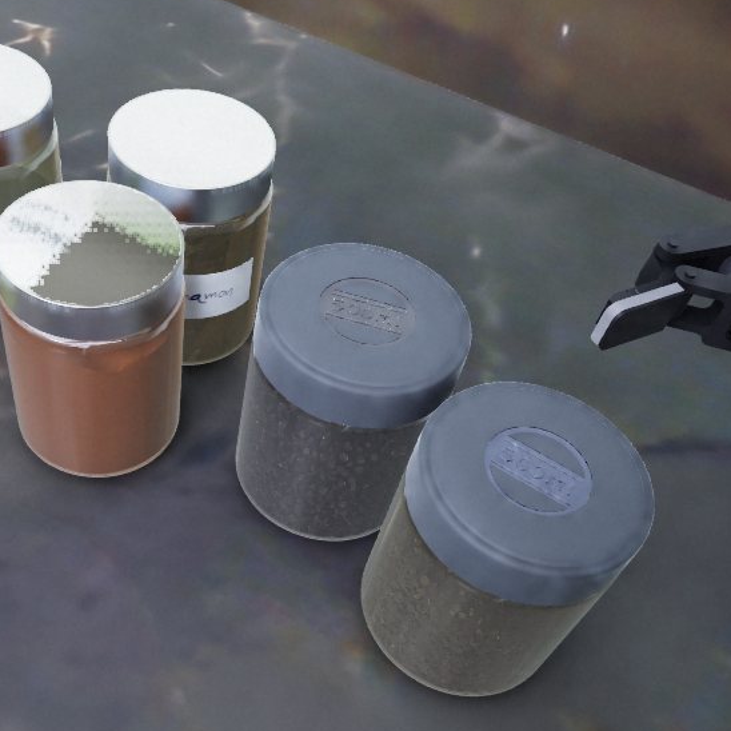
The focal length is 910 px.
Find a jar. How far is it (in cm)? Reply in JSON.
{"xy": [482, 659], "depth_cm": 36.1}
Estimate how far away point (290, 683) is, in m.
0.390
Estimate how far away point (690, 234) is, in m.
0.398
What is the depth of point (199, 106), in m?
0.434
